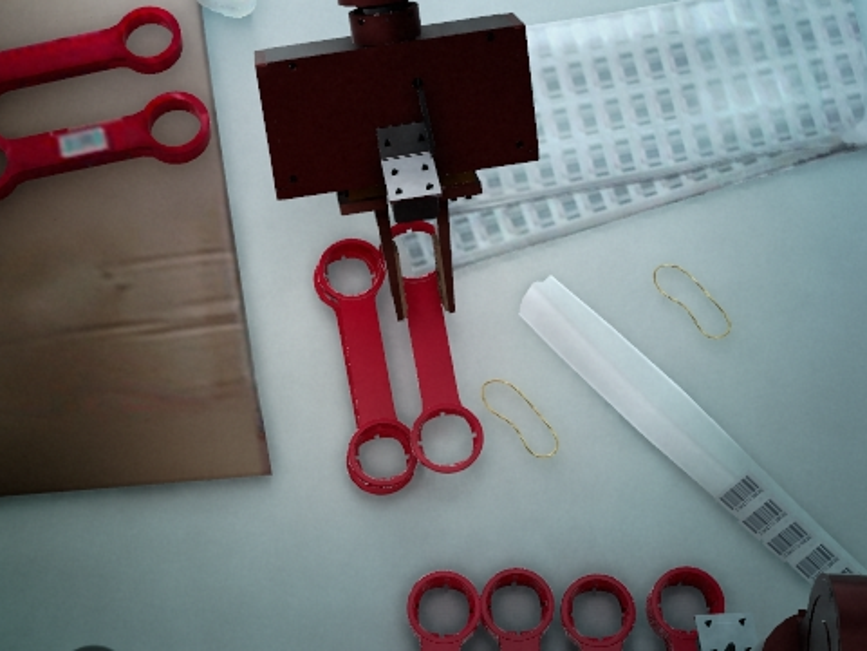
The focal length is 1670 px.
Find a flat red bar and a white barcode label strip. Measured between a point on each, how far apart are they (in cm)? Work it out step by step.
Flat red bar: at (432, 398), depth ≈ 91.3 cm
White barcode label strip: at (613, 357), depth ≈ 95.2 cm
Gap in the image plane ≈ 10.6 cm
Depth gap = 95.2 − 91.3 = 3.9 cm
Distance = √(gap in the image plane² + depth gap²) = √(10.6² + 3.9²) = 11.3 cm
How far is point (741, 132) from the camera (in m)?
1.002
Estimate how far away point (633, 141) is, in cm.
100.1
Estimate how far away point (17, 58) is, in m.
1.005
